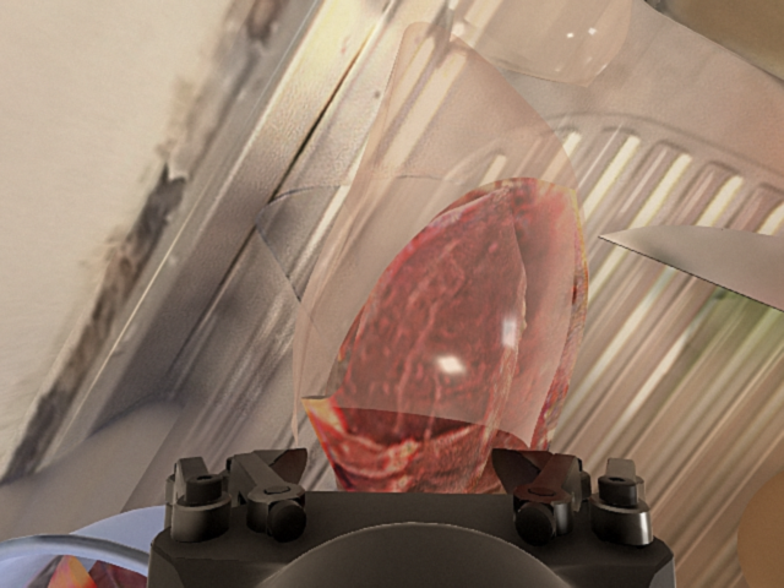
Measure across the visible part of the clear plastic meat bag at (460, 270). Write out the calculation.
Actual size ~ 12.1 cm
Edges: (334, 222), (570, 312)
Apparent size = sqrt((570 - 334)**2 + (312 - 222)**2) = 253 px
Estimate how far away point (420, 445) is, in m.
0.178
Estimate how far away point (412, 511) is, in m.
0.086
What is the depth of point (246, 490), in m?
0.091
